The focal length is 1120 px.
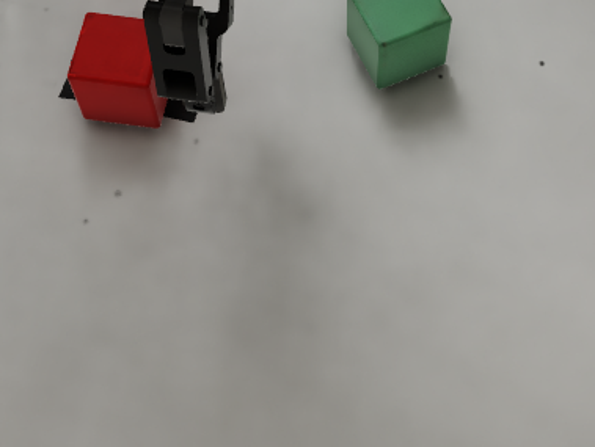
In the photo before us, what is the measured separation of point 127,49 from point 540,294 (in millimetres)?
273

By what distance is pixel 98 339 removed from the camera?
622 mm

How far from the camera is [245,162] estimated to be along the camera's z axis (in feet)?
2.188

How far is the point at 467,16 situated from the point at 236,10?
0.480 feet

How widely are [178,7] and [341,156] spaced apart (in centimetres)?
19.7

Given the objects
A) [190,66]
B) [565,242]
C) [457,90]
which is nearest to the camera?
[190,66]

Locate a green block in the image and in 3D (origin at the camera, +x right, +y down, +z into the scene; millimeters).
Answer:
(416, 27), at (69, -114, 648)

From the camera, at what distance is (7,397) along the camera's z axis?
60.9cm

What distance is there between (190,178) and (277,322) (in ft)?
0.344

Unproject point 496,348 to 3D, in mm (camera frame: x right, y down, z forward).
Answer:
(109, 69, 610)

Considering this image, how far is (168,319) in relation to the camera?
625 mm

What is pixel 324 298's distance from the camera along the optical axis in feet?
2.057

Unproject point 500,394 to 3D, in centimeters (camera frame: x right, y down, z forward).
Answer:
(10.9, 9.2, 59.9)

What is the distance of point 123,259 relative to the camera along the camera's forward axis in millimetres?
642

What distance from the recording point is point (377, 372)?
1.991 feet

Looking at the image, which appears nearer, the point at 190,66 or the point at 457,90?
the point at 190,66

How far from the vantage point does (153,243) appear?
646 mm
